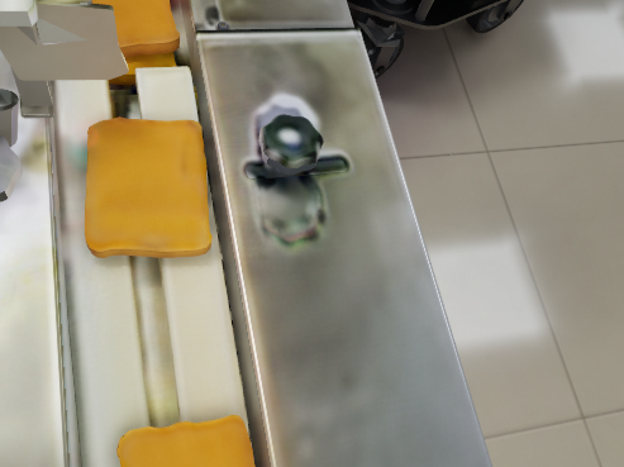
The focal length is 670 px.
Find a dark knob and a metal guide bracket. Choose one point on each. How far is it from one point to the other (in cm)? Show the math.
Dark knob: pixel (290, 148), depth ≈ 38.3 cm
Metal guide bracket: pixel (34, 52), depth ≈ 35.6 cm
Gap in the image plane ≈ 14.3 cm
Depth gap = 38.3 - 35.6 = 2.7 cm
Distance = √(gap in the image plane² + depth gap²) = √(14.3² + 2.7²) = 14.6 cm
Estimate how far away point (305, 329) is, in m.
0.370
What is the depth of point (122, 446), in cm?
34.6
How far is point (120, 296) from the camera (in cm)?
38.8
